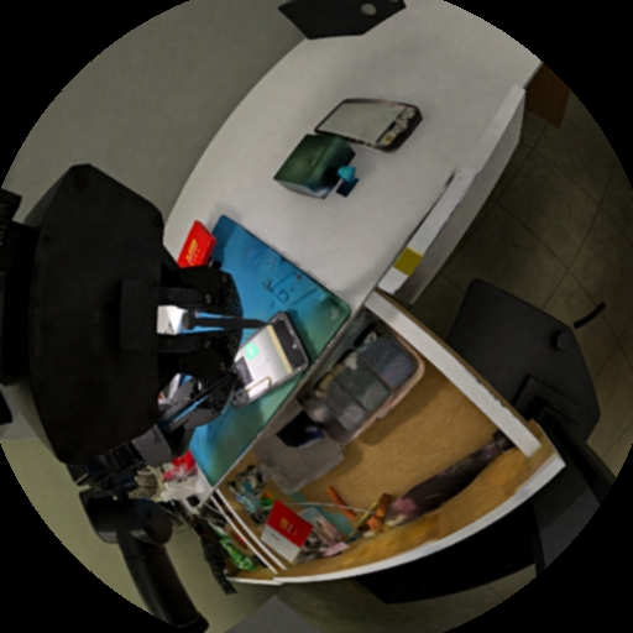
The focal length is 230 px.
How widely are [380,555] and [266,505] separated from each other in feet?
0.835

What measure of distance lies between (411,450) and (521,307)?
19.18 inches

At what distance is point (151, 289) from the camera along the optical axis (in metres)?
0.066

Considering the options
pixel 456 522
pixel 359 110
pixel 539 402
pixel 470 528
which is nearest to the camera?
pixel 470 528

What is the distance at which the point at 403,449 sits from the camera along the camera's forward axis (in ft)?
0.872

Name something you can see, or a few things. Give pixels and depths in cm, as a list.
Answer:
- grey screwdriver (189, 322): 14.9 cm
- open phone (362, 129): 20.1 cm
- dark green box (317, 176): 21.0 cm

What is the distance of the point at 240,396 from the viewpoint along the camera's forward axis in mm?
289

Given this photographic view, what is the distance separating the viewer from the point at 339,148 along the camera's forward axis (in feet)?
0.658

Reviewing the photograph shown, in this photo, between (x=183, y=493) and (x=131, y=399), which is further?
(x=183, y=493)

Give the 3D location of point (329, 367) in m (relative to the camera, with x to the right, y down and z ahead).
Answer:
(0.018, 0.073, 0.328)

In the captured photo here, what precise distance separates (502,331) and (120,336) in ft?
2.244

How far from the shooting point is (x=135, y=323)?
0.056 metres

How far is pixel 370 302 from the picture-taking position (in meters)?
0.246

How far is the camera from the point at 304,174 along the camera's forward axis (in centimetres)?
21.4

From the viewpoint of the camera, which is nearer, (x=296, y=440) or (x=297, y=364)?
(x=297, y=364)

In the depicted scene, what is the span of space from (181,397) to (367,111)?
0.417 m

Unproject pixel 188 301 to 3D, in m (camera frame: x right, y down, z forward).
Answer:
(-0.065, -0.008, 0.107)

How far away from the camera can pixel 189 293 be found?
10.8cm
